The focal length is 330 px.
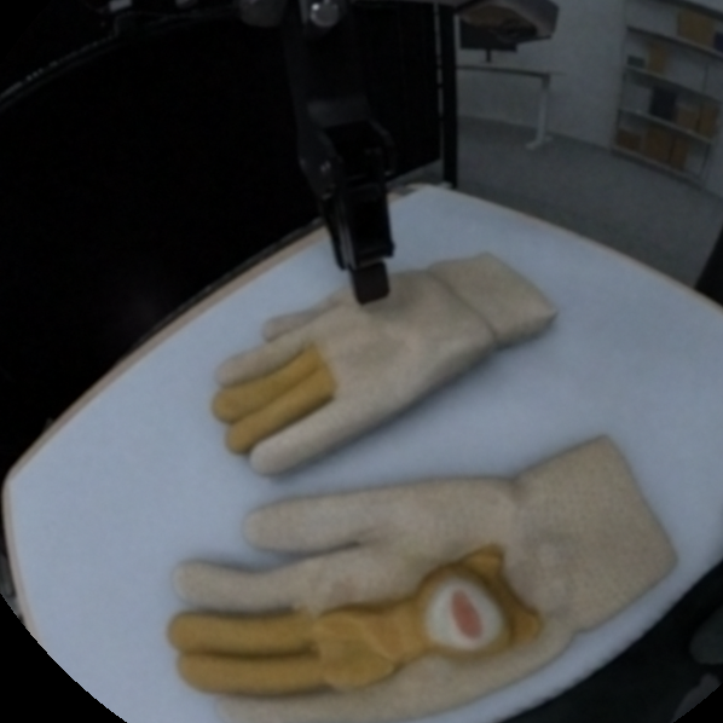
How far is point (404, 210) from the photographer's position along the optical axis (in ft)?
0.938

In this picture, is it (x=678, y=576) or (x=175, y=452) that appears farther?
(x=175, y=452)

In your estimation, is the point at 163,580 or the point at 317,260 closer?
the point at 163,580

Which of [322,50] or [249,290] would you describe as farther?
[249,290]

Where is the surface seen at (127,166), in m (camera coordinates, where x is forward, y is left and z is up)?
(0.608, 0.635, 0.479)

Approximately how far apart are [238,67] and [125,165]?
0.420 m

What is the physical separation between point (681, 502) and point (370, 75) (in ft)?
4.633

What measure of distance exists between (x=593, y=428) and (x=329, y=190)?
163 millimetres

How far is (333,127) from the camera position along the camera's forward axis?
10.6cm

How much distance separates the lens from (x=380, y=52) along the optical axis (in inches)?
34.82

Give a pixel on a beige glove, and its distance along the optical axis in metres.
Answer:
(492, 582), 0.085 metres

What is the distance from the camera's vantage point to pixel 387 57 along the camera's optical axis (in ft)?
2.970

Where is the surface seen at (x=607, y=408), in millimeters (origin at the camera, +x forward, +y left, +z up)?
(133, -123, -27)

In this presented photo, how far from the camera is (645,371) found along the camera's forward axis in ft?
0.457

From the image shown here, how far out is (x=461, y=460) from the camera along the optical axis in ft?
0.444

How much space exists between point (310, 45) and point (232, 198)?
986mm

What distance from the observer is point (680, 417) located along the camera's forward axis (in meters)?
0.117

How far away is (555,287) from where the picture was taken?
0.193 m
